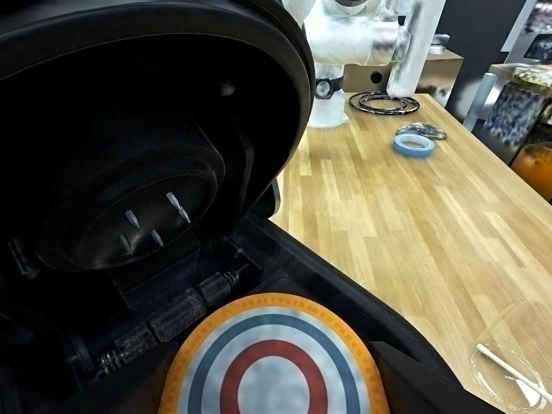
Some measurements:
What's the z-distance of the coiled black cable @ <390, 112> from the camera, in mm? About 955 mm
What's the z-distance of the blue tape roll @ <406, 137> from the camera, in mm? About 803 mm
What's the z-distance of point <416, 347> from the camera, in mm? About 100 mm
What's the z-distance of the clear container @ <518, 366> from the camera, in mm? About 280 mm
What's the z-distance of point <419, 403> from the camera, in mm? About 53 mm
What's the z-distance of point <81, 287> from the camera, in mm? About 129 mm
